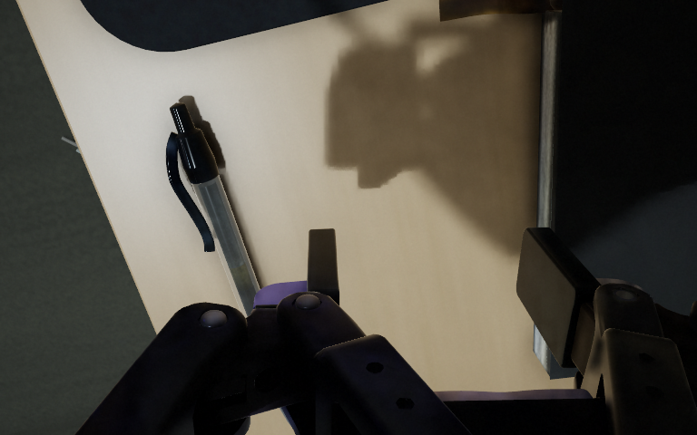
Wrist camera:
Question: The clear pen at (x=240, y=277) is less than 13 centimeters from camera, true?
Answer: No

Question: Tell me the distance from the viewpoint to the surface at (x=386, y=331). Answer in centimetres. No need to be exact. Just the number.
Answer: 24

Question: Tell me the distance between the camera and the surface at (x=555, y=41). Answer in centimetres. No need to be exact. Just the number.
Answer: 19

Question: Going by depth from the camera, is the surface at (x=391, y=121) the nearer one relative to the surface at (x=133, y=431)?
Answer: No

Question: From where this photo was taken, how far away is the surface at (x=472, y=112)? Answer in centimetres. No need to be exact. Just the number.
Answer: 21

